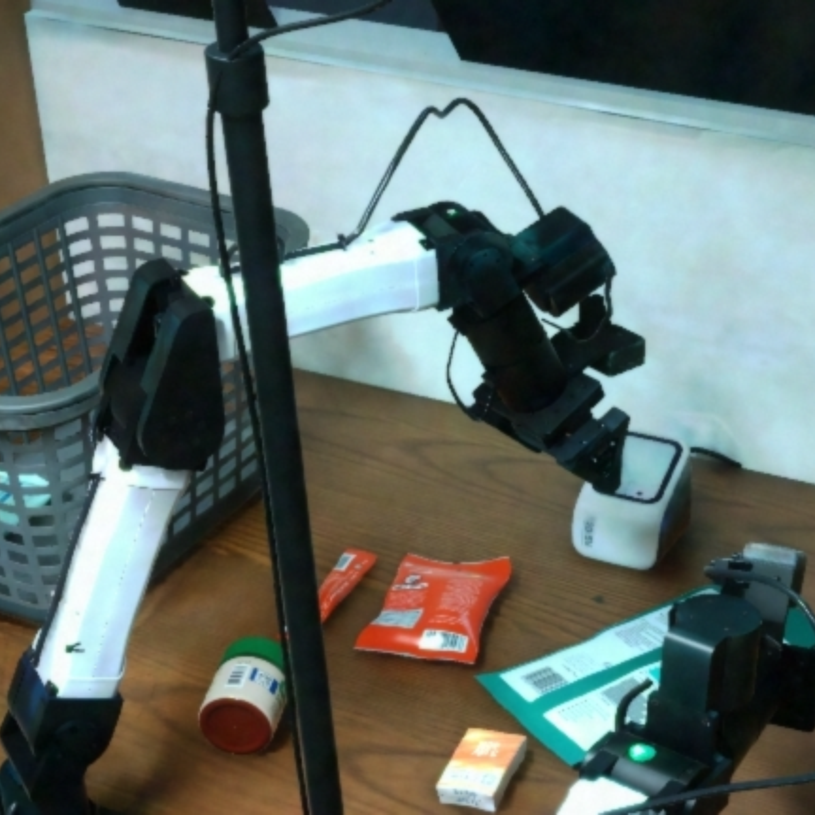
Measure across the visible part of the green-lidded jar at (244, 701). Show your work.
Physical size ≈ 8.3 cm
Endpoints: (224, 750), (264, 658)
Size in pixels = √((264 - 224)² + (750 - 658)²) = 100 px
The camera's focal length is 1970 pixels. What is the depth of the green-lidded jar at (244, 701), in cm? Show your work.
Distance from the camera = focal length · physical size / size in pixels = 1970 · 8.3 / 100 = 163.5 cm
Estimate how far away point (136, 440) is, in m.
1.387
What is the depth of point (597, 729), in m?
1.689
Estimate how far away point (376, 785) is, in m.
1.639
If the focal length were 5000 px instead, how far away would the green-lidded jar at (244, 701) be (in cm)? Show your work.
Distance from the camera = focal length · physical size / size in pixels = 5000 · 8.3 / 100 = 415.0 cm
